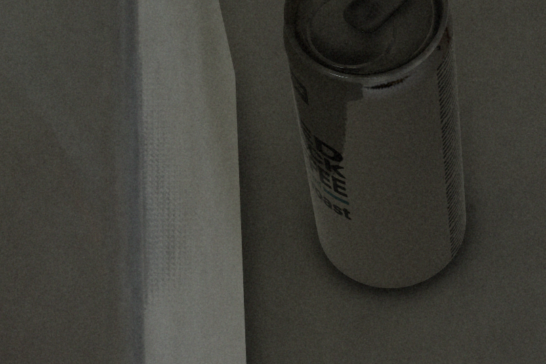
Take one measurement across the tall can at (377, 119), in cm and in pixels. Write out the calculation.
Actual size ≈ 5.6 cm
Edges: (298, 124), (459, 114)
Size in the image = √((459 − 298)² + (124 − 114)²) = 161 px
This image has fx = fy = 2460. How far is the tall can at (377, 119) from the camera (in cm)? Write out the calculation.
Depth = focal length × actual size / size in the image = 2460 × 5.6 / 161 = 85.6 cm
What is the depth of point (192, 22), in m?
0.805
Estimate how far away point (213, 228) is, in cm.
81.5
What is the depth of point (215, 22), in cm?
89.4
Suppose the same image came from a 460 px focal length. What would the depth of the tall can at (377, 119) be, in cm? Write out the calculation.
Depth = focal length × actual size / size in the image = 460 × 5.6 / 161 = 16.0 cm
